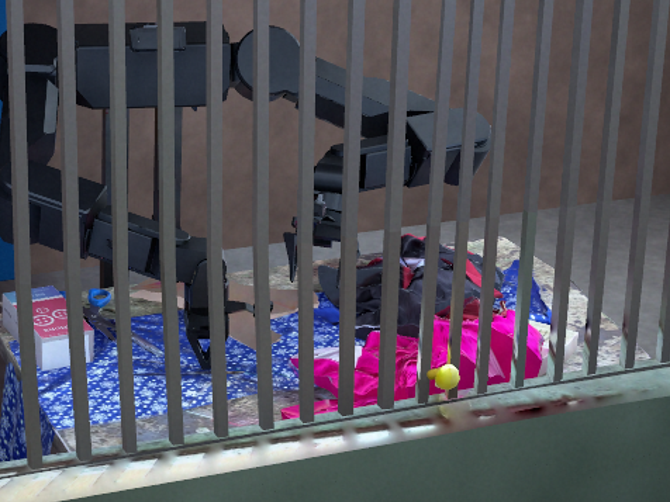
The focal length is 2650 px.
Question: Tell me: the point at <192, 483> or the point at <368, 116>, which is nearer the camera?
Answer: The point at <192, 483>.

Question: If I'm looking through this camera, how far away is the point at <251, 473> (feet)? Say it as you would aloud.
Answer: Thirteen feet.

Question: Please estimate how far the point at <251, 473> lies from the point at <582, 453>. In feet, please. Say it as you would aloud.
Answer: Two feet.

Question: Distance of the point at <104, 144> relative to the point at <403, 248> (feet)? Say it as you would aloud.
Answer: Two feet.

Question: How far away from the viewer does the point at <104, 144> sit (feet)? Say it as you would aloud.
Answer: Fifteen feet.

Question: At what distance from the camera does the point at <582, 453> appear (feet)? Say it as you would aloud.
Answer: Fourteen feet.

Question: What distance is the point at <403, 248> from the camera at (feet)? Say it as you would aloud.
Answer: Fifteen feet.

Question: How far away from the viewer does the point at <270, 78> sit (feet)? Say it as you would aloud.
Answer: Fifteen feet.

